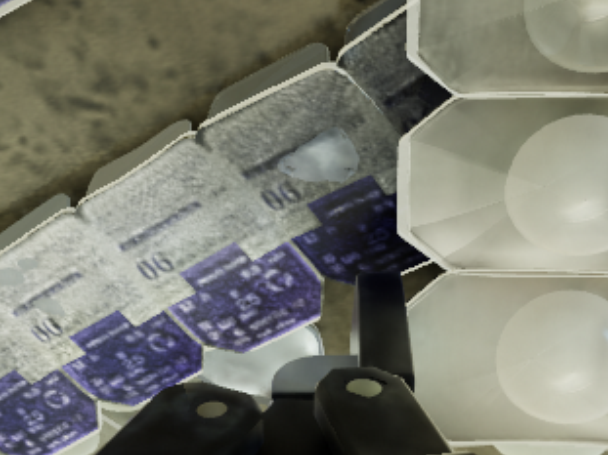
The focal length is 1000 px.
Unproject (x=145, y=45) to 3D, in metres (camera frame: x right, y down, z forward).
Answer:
(-0.027, -0.031, 0.169)

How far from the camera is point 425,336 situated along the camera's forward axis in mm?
162

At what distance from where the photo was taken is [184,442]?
0.112 metres

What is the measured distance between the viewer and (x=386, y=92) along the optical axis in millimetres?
156

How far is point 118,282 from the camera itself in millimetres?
189

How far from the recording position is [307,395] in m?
0.134

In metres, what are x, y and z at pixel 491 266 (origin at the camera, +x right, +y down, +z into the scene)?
(0.030, 0.006, 0.159)

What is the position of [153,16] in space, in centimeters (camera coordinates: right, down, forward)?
(-2.5, -3.5, 16.5)

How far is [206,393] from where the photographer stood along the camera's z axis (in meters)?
0.122

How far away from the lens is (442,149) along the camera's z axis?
0.152 m

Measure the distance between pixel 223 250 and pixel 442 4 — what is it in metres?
0.064

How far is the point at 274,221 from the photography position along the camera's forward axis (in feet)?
0.580

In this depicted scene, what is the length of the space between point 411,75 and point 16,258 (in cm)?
8.4

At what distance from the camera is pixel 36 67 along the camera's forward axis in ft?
0.578
